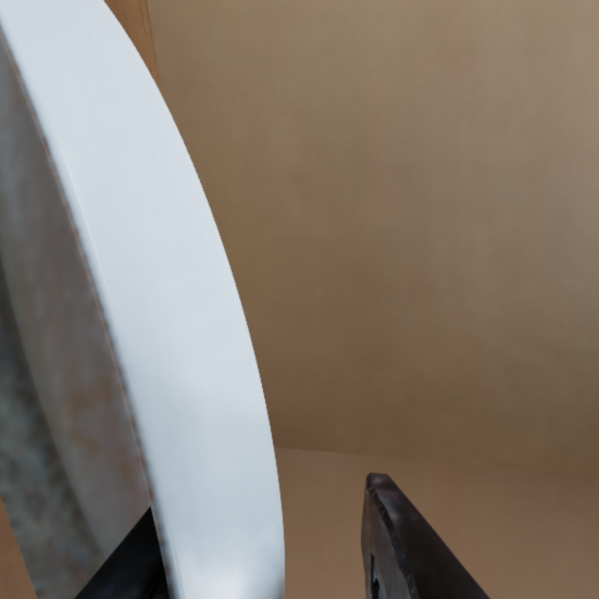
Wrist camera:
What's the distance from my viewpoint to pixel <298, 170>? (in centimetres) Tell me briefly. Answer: In this image, the depth of pixel <298, 170> is roughly 44 centimetres.
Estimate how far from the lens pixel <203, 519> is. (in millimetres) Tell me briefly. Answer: Relative to the camera, pixel <203, 519> sits at a depth of 67 millimetres.
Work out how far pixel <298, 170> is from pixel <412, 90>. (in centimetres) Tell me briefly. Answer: The distance of pixel <298, 170> from pixel <412, 90> is about 9 centimetres.
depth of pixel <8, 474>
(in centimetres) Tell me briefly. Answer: The estimated depth of pixel <8, 474> from the camera is 21 centimetres.
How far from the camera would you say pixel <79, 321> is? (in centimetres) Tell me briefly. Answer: In camera coordinates, pixel <79, 321> has a depth of 14 centimetres.
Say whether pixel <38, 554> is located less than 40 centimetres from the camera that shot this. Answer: Yes
